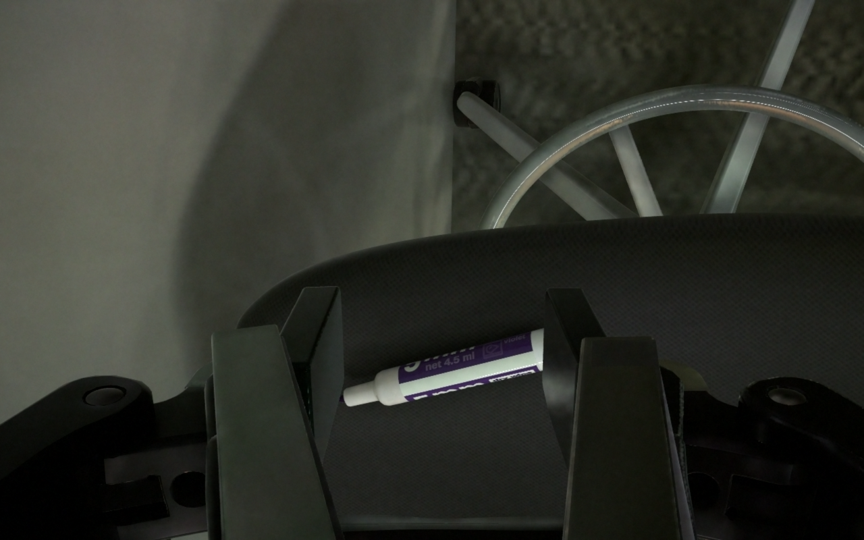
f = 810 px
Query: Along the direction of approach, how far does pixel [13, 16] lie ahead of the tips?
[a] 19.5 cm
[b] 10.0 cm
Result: a
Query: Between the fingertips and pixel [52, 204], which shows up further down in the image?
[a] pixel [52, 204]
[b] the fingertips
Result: b
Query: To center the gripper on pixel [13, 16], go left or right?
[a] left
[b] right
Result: a
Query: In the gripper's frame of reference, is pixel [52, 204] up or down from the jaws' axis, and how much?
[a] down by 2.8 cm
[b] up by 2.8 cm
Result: a
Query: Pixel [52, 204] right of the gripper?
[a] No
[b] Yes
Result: a
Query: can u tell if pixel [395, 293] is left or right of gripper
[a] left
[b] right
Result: a
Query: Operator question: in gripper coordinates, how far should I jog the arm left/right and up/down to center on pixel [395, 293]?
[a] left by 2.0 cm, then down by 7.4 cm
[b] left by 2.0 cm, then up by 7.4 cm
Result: a
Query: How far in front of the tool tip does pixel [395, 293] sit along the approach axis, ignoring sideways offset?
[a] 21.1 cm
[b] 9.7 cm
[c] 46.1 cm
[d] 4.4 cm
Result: a
